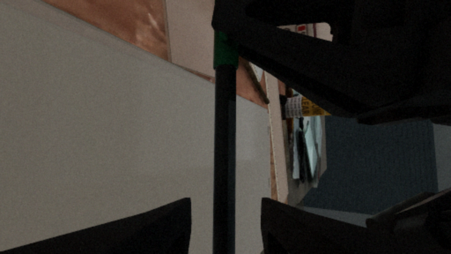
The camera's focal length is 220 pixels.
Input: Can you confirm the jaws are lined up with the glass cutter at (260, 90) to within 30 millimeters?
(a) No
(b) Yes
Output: a
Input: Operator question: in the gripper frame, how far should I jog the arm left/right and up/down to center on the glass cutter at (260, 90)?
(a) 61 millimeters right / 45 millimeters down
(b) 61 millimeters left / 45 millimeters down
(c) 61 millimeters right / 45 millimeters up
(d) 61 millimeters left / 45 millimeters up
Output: c
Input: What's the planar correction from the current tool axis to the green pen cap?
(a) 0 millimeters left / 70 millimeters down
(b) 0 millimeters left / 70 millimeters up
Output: b
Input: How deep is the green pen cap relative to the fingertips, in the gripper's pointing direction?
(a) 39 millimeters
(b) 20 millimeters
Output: b
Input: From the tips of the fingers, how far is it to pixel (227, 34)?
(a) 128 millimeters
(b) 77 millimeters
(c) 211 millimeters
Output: b
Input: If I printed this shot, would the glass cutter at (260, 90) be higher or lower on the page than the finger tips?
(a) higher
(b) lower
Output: a
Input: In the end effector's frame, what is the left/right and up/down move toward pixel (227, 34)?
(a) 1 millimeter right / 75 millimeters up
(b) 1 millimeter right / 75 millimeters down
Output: a
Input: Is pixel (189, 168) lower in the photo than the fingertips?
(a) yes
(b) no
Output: b
